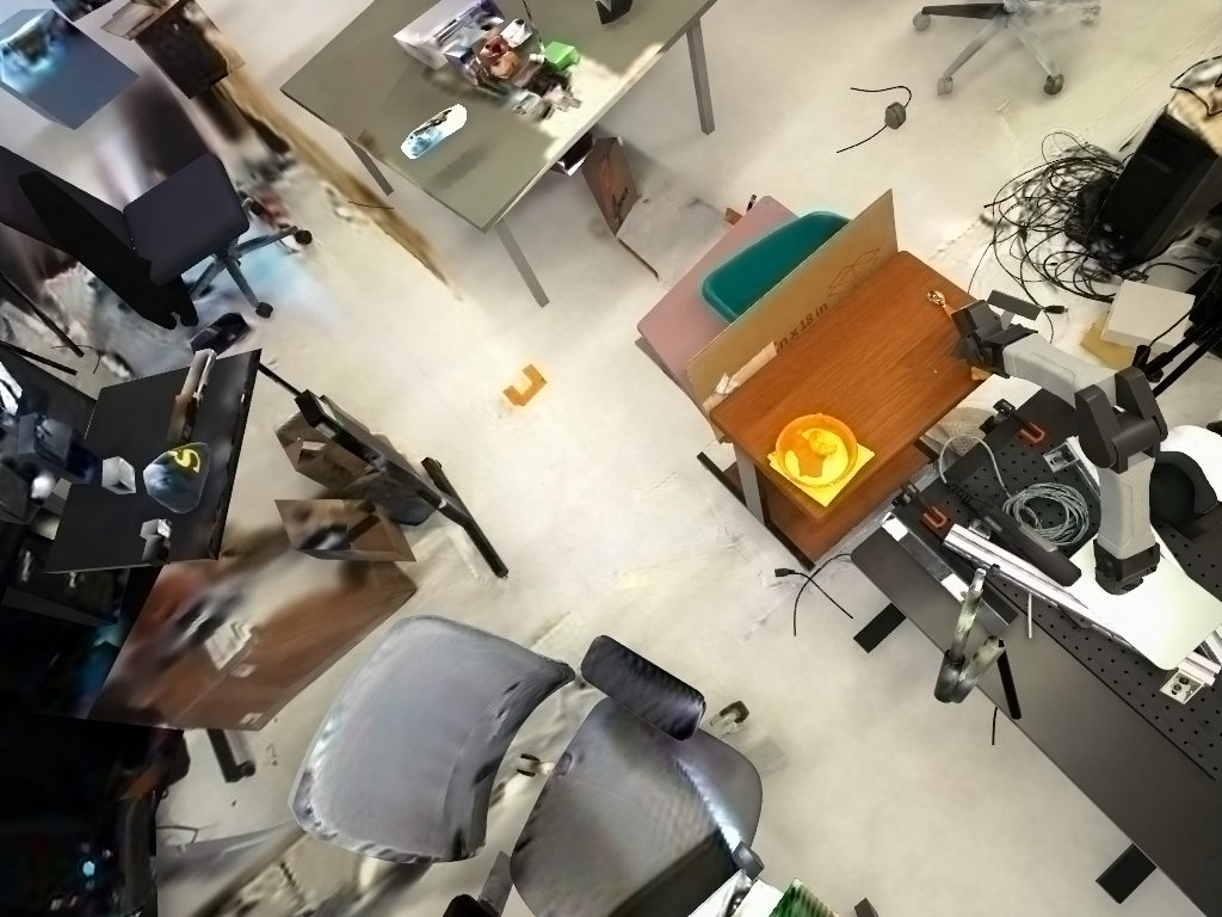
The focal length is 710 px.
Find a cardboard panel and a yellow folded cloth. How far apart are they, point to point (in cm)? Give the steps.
Cardboard panel: at (764, 320), depth ≈ 153.9 cm
Yellow folded cloth: at (832, 472), depth ≈ 146.3 cm
Gap across the image ≈ 35.0 cm
Depth gap = 153.9 - 146.3 = 7.6 cm
Distance = √(gap across the image² + depth gap²) = √(35.0² + 7.6²) = 35.8 cm
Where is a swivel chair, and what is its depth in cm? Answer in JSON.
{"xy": [1017, 22], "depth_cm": 257.7}
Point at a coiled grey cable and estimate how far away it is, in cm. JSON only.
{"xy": [1040, 488], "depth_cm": 137.5}
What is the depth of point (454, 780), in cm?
143.3
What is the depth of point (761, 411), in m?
1.569
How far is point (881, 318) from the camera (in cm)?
158.2
